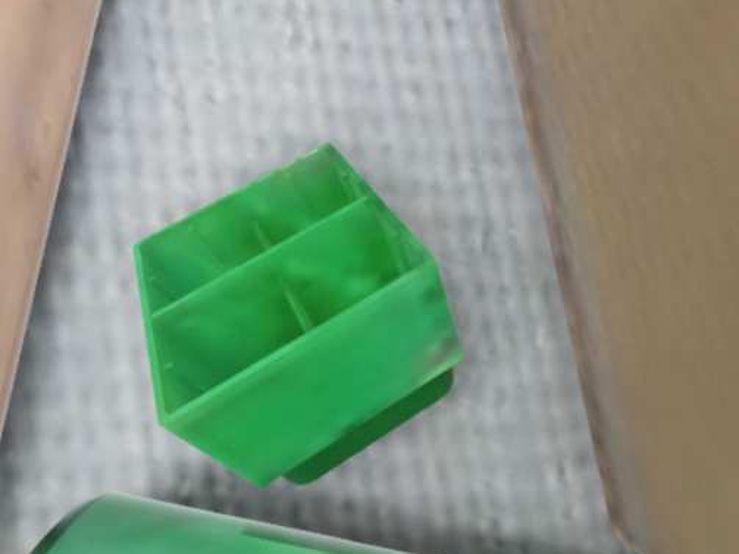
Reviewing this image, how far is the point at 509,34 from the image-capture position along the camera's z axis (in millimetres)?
160

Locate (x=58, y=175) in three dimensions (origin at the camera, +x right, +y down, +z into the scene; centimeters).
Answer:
(-9.0, -3.0, 14.0)

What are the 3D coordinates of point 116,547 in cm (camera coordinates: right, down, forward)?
(-5.2, 5.6, 10.1)

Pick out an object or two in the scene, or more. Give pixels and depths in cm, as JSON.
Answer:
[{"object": "green compartment container", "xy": [331, 338], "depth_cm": 9.5}]

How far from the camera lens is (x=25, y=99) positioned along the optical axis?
0.417 feet

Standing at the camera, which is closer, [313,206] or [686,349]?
[686,349]

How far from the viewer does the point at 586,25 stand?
0.388 ft

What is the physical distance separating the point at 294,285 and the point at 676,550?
12.6 centimetres

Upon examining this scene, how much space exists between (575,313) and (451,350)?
2.27 inches

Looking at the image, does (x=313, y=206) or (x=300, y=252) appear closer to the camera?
(x=300, y=252)

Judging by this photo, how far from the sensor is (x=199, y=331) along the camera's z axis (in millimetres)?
119

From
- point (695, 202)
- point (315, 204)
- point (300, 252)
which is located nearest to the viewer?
point (695, 202)

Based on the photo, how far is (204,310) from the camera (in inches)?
4.55

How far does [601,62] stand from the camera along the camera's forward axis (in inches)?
4.53

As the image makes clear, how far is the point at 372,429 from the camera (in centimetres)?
12.9

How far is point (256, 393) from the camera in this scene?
0.095 meters

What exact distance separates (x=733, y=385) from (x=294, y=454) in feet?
0.328

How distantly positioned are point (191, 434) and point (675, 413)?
114 millimetres
